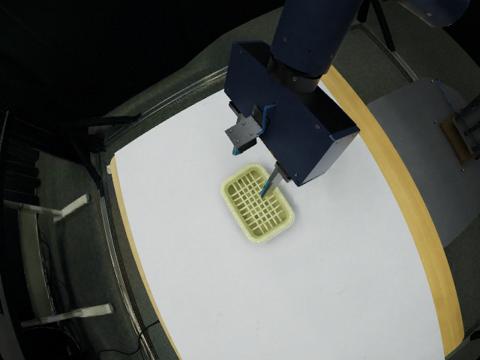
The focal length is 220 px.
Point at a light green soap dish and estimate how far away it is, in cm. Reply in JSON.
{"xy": [226, 183], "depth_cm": 38.0}
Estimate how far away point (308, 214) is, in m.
0.368
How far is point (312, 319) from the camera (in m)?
0.322
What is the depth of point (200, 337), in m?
0.353
